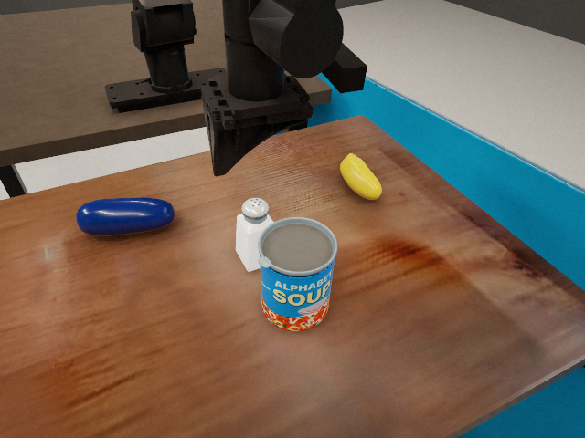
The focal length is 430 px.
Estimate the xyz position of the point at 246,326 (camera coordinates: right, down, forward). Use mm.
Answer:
(-43, 100, 399)

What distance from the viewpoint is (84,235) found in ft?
1.586

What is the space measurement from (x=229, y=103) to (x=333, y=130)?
0.292 metres

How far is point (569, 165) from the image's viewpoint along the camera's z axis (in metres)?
1.952

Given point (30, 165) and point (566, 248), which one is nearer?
point (566, 248)

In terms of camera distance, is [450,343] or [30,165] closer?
[450,343]

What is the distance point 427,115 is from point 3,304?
0.572 m

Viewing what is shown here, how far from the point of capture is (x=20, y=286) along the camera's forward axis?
0.427 metres

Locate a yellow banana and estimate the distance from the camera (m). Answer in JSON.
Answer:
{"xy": [357, 172], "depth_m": 0.534}

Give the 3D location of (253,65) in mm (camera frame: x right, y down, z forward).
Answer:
(-35, -139, 386)

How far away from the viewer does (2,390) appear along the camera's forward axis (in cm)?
34.8

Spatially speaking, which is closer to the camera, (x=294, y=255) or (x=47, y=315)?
(x=294, y=255)

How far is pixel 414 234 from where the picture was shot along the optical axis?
49.8 cm

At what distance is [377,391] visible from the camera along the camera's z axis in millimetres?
356

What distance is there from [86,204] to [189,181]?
0.139 meters

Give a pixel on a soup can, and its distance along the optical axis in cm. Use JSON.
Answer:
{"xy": [312, 251], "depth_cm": 36.4}

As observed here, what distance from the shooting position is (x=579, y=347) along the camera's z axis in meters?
0.391

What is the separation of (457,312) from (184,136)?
184.4 cm

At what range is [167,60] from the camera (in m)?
0.645
